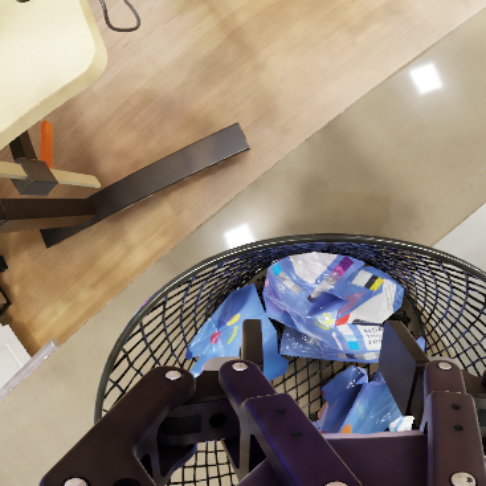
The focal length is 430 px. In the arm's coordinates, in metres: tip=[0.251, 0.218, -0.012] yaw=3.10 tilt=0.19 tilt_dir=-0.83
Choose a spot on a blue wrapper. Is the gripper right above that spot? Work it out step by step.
Blue wrapper: at (307, 290)
Spot straight below the gripper: (319, 320)
Error right in the picture ≈ -0.007 m
Error up in the picture ≈ 0.015 m
Picture right, in the arm's axes = (cos(yaw), sin(yaw)) = (cos(3.10), sin(3.10)) = (-0.999, 0.042)
Picture up, in the arm's axes = (-sin(yaw), cos(yaw)) = (-0.042, -0.999)
Move = error right * picture right + error up * picture up = -0.007 * (-0.999, 0.042) + 0.015 * (-0.042, -0.999) = (0.006, -0.015) m
Goal = tip + move = (0.251, 0.218) + (0.006, -0.015) = (0.257, 0.203) m
Distance to move = sqrt(0.006^2 + (-0.015)^2) = 0.016 m
Lined up (within 0.02 m)? 0.016 < 0.02, so yes
